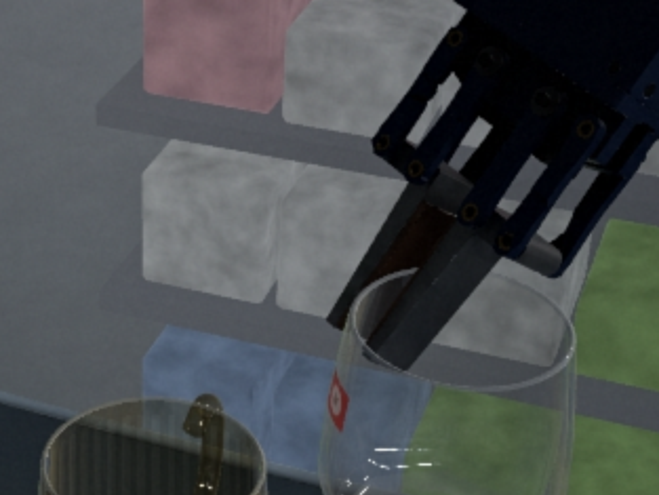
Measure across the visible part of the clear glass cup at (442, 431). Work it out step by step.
Actual span ≈ 8.2 cm
Opposite edges: (324, 420), (572, 445)
Apparent span = √((572 - 324)² + (445 - 420)²) = 249 px
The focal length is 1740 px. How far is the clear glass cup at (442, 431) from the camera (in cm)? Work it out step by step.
Distance = focal length × actual span / apparent span = 1740 × 8.2 / 249 = 57.3 cm
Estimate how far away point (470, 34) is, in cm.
59.2
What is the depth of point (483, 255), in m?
0.585
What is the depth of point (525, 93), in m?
0.574
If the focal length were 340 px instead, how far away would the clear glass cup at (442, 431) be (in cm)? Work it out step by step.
Distance = focal length × actual span / apparent span = 340 × 8.2 / 249 = 11.2 cm
